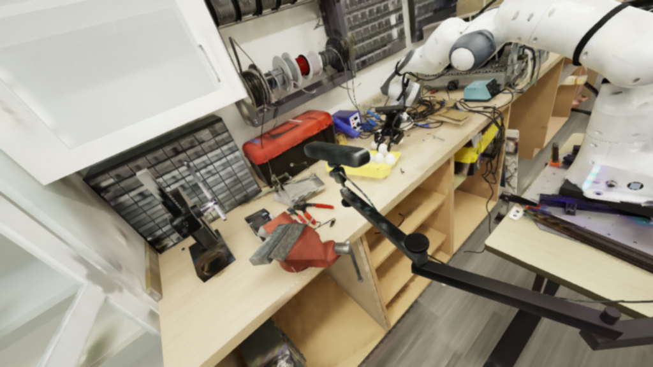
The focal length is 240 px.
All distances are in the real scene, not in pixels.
As the crow flies, the point at x=380, y=162 to the point at x=420, y=90 is 36.3 cm.
When the point at x=380, y=162 and the point at x=630, y=9 are compared by distance to the camera, the closer is the point at x=630, y=9.
From the camera's viewpoint, the closer of the point at x=505, y=41 and the point at x=514, y=276 is the point at x=505, y=41.
